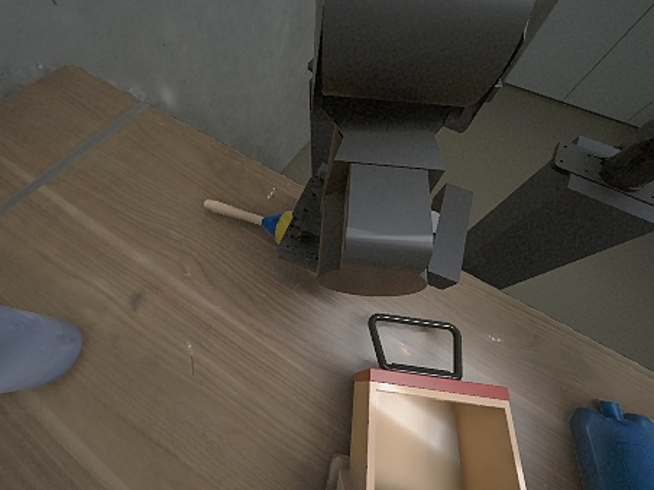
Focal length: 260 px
(1) Of the two, the point at (534, 328) and the point at (385, 214), which one is farther back? Answer in a sentence.
Solution: Out of the point at (534, 328) and the point at (385, 214), the one further from the camera is the point at (534, 328).
(2) Is the maraca at (277, 224) more distant from the camera than 0.5 m? Answer yes or no.
Solution: No.
(3) Say how far the point at (553, 198) is from the maraca at (277, 224). Answer in a sentence.
Solution: The segment joining the point at (553, 198) and the maraca at (277, 224) has a length of 0.477 m.
(4) Which is more close to camera, the drawer at (395, 448) or the point at (185, 0)? Answer in a sentence.
Solution: The drawer at (395, 448) and the point at (185, 0) differ in depth, and the closer of them is the drawer at (395, 448).
(5) What distance separates the point at (447, 460) from the camera? Answer in a sentence.
Solution: The distance from the camera to the point at (447, 460) comes out to 0.259 m.
(6) Going by depth from the camera, is the point at (161, 236) the nearer one relative to the point at (415, 263)? Answer yes or no.
Solution: No.
(7) Tell me how far it is between the point at (415, 263) and the drawer at (395, 448). Answer in a sentence.
Solution: distance from the point at (415, 263) to the drawer at (395, 448) is roughly 0.253 m
